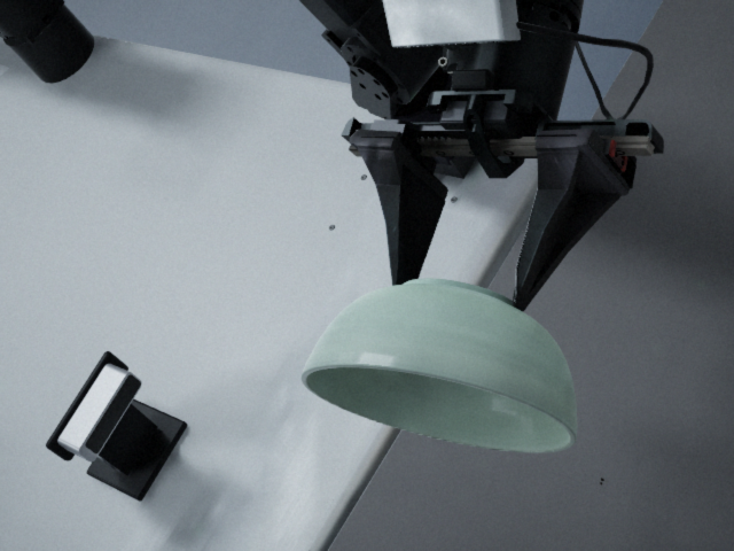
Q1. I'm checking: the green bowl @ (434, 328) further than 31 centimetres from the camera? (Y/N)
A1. Y

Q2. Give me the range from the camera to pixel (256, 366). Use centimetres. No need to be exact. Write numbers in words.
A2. one hundred one centimetres

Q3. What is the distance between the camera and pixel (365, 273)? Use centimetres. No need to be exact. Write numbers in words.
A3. one hundred one centimetres

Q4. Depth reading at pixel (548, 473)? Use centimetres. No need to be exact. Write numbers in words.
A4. eighty-five centimetres

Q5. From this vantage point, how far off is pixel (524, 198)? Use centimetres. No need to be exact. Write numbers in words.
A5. ninety-nine centimetres

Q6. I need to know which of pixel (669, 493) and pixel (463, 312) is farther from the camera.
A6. pixel (669, 493)

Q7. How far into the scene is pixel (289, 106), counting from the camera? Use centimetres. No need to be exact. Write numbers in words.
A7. one hundred sixteen centimetres

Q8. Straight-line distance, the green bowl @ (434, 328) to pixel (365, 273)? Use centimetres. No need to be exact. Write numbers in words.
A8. forty-one centimetres

